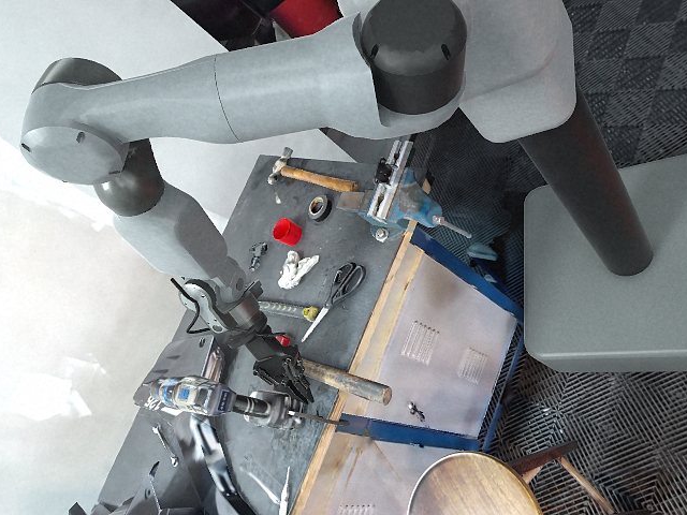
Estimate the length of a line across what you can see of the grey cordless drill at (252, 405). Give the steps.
Actual span ~ 37.3 cm
Edge pixels: (145, 384), (349, 424)
Apparent span = sqrt((349 - 145)**2 + (424 - 384)**2) = 208 px
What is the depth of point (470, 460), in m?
0.913
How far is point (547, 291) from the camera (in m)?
1.433
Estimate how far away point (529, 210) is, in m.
1.569
